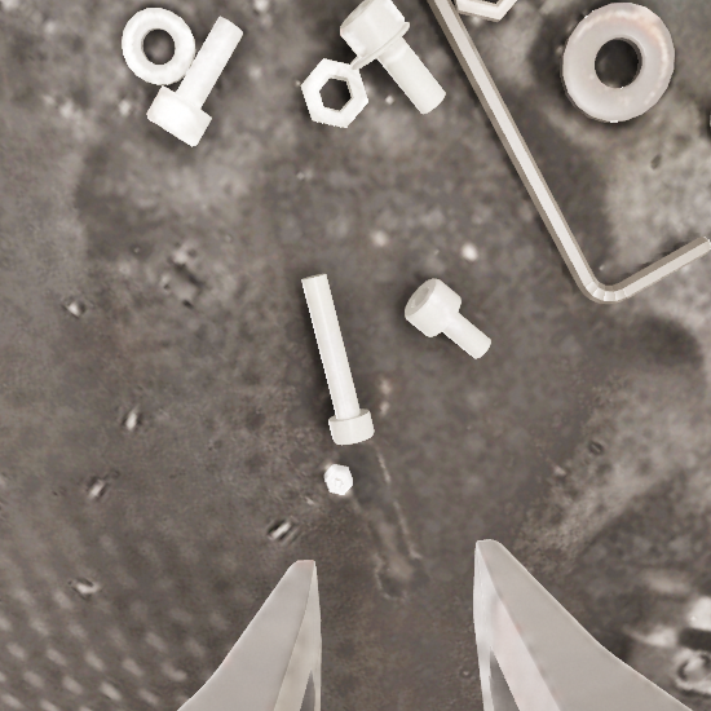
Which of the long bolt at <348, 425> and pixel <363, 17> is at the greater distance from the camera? long bolt at <348, 425>
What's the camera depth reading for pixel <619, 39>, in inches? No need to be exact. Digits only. 6
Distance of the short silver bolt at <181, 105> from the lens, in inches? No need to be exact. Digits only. 5
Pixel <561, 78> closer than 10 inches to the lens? yep
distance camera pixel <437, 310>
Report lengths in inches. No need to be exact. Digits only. 6
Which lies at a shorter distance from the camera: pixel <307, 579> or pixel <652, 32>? pixel <307, 579>
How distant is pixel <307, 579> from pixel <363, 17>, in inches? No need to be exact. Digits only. 3
